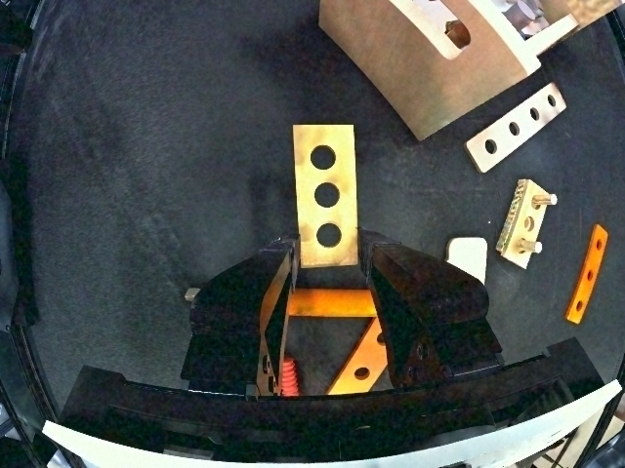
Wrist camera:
Prompt: What is the distance between the camera and the wooden block at (342,211) in millimetres?
Response: 140 mm

Prompt: Based on this photo, what's the distance between the flat wooden strip at (496,131) and the orange flat strip at (580,294) in millimetres?
Response: 204 mm

Prompt: Judge whether the orange flat strip at (580,294) lies more than 510 mm away from the camera. Return a boolean.
Response: false

Prompt: Can you estimate how far point (153,357) is from the wooden block at (342,211) in millimetres?
Response: 215 mm

Prompt: Can you tell how far point (95,198) is from the camera in millimetres?
Response: 206 mm

Prompt: What's the depth of the flat wooden strip at (496,131) in this frame in millimetres?
Response: 198 mm

Prompt: What's the z-distance of point (286,12) from the camera in millimetres?
Response: 193 mm

Prompt: In this picture, how far from the camera is point (300,301) in millimetres?
Response: 194 mm

